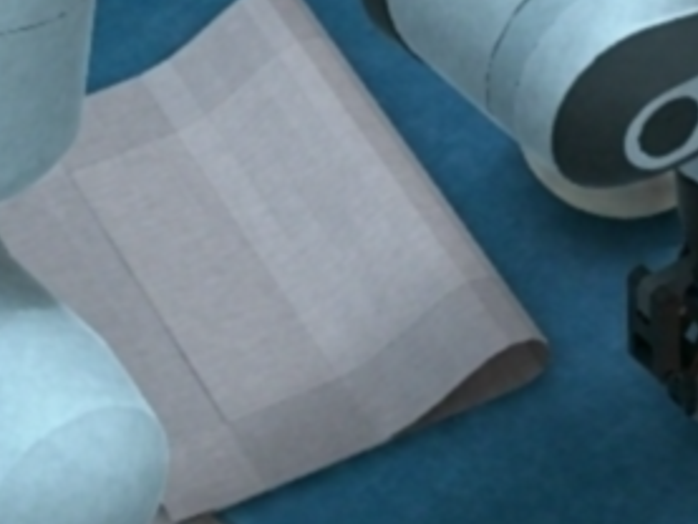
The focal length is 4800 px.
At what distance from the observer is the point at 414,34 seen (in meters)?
2.131

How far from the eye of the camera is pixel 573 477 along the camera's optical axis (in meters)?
2.327

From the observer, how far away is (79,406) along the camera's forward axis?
6.052ft

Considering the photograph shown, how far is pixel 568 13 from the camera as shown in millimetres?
2067

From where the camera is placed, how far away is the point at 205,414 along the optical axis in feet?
7.773

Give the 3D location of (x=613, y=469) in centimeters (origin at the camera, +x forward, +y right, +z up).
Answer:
(232.8, 12.8, -10.1)

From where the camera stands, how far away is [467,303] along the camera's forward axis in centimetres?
236.7

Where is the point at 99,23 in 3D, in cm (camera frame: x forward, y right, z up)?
(257.8, -13.4, 12.8)

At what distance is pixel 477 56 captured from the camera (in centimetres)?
209.6

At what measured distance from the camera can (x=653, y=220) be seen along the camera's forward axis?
2.443 metres

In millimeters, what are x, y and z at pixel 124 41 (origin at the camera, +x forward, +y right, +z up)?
(2567, -120, 118)

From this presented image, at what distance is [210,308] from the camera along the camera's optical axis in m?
2.419

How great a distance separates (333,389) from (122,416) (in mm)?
526
